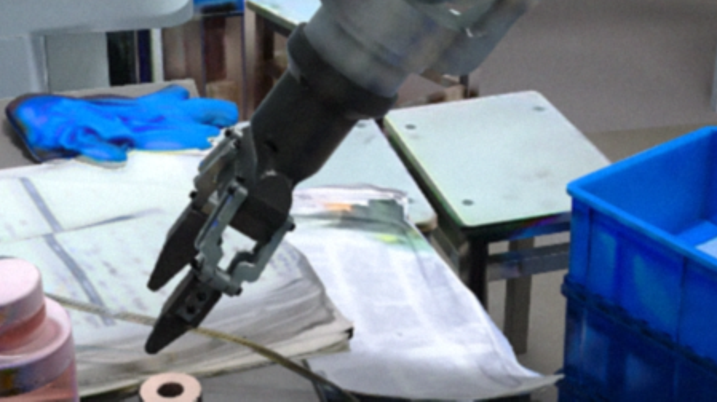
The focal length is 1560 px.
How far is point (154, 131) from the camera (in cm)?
135.2
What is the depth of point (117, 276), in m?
1.14
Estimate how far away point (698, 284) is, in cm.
150.8
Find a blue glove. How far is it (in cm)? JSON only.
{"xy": [91, 120], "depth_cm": 134.7}
